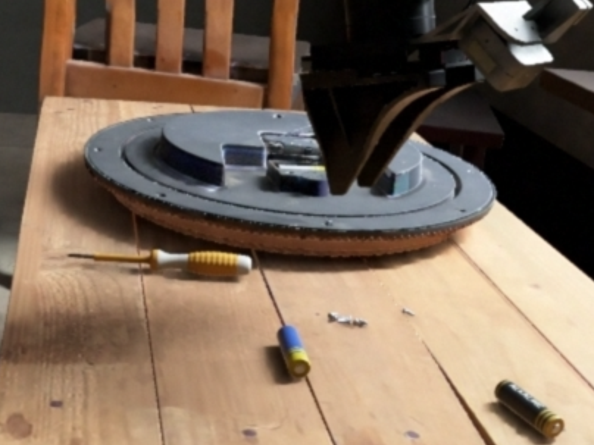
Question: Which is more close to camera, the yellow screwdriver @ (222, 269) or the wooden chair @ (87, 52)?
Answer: The nearer one is the yellow screwdriver.

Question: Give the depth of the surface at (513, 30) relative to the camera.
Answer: It's 58.9 centimeters away.

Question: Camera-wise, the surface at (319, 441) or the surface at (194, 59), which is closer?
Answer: The surface at (319, 441) is closer.

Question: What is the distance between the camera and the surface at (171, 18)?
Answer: Estimated at 160.2 centimeters.

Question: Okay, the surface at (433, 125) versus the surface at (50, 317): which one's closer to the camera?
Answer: The surface at (50, 317) is nearer the lens.

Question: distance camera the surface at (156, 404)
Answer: That's 57.8 centimeters.

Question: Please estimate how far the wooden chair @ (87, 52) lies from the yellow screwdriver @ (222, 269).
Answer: ~100.3 centimeters

